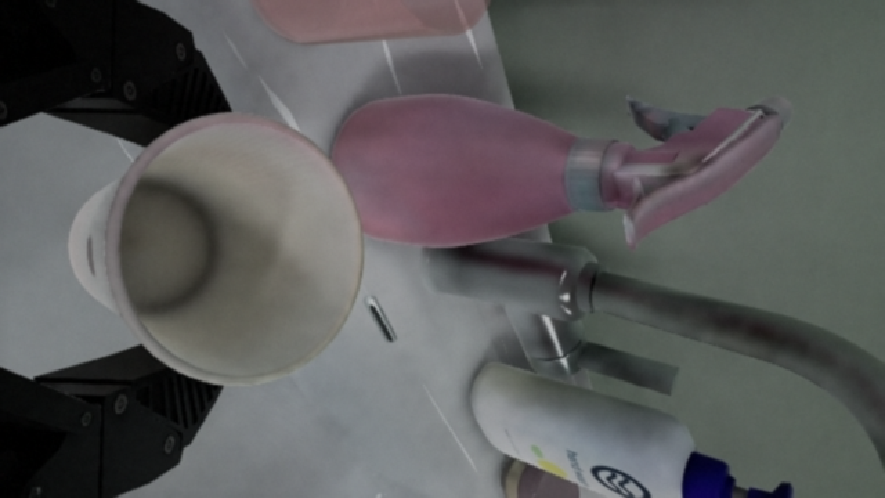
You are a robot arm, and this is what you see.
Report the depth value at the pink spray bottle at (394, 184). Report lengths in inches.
10.0in

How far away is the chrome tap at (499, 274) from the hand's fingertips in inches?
6.6in

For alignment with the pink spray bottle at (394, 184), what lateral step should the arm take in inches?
Right by 2.4in

